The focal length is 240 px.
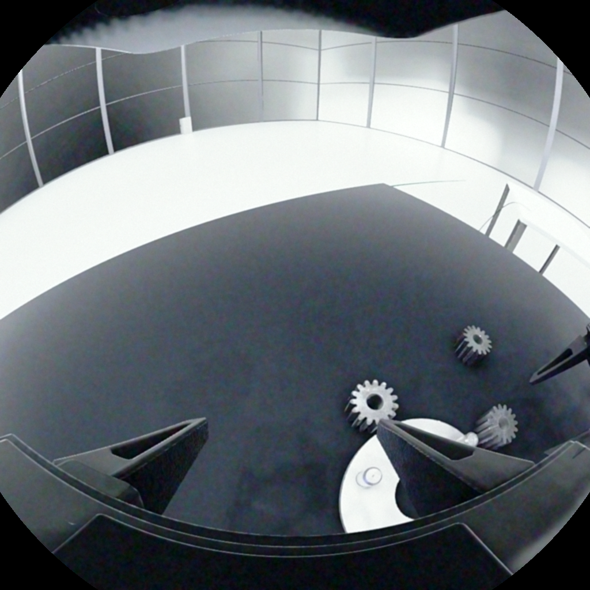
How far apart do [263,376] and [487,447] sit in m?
0.24

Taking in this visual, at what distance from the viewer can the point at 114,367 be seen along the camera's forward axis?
0.717ft

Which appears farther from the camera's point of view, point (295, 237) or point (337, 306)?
point (295, 237)

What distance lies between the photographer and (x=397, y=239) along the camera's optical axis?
0.42 m

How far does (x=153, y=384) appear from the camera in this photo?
211 millimetres

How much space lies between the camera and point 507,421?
0.484ft

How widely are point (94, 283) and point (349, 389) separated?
429 mm

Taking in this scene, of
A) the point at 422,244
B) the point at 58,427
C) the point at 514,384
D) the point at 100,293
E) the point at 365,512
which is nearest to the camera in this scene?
the point at 365,512

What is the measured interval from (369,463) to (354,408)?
0.05 meters

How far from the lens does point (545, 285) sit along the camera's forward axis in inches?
13.41

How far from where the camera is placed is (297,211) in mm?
495

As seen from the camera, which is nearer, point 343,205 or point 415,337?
point 415,337

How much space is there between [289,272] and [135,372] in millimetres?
238

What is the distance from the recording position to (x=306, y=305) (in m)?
0.30

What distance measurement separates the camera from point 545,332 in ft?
0.82

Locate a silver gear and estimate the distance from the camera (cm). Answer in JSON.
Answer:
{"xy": [373, 396], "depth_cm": 18.9}

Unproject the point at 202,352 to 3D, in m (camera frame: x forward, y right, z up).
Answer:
(0.243, -0.098, -0.062)

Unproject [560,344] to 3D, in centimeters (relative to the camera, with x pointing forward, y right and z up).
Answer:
(22.8, 44.7, -8.4)
